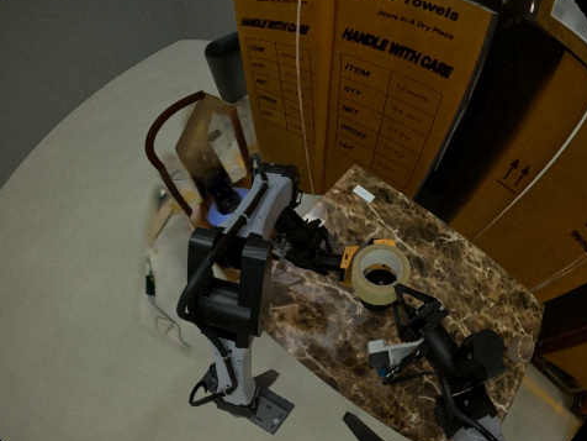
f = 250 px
Operator: The empty tape core located at (514, 346) closer than the brown chair located at (199, 152)?
A. Yes B. No
Robot: A. Yes
Operator: need distance the spot at (274, 143) to the brown chair located at (199, 152)
A. 0.958m B. 0.490m
Robot: B. 0.490m
Operator: Checking: how far is the pale yellow tape roll located at (370, 256) from my camera right now?
A. 0.465m B. 0.985m C. 0.220m D. 0.104m
Robot: A. 0.465m
Operator: camera to the spot at (374, 125) distance pls
A. 0.925m B. 1.335m
Robot: A. 0.925m
Operator: Check which of the spot at (300, 240) and the spot at (443, 164) is farther from the camera.
A. the spot at (443, 164) B. the spot at (300, 240)
Robot: A. the spot at (443, 164)
Operator: If you measured from the camera, would the spot at (554, 239) or the spot at (394, 292) be closer?
A. the spot at (554, 239) B. the spot at (394, 292)
Robot: B. the spot at (394, 292)
